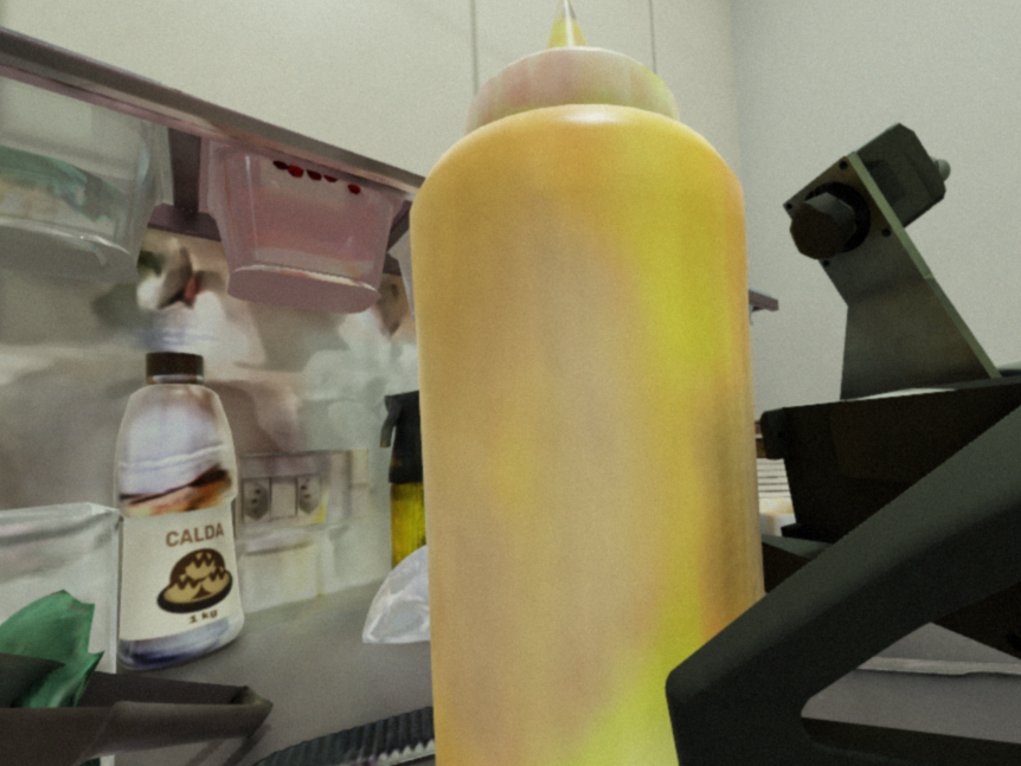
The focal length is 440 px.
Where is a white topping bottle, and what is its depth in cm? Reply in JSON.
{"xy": [196, 455], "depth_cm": 36.0}
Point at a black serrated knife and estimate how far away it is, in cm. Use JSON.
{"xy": [373, 751], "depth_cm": 23.2}
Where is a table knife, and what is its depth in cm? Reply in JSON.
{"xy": [941, 664], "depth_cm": 28.8}
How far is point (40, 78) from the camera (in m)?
0.25
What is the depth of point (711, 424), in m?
0.08
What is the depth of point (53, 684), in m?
0.15
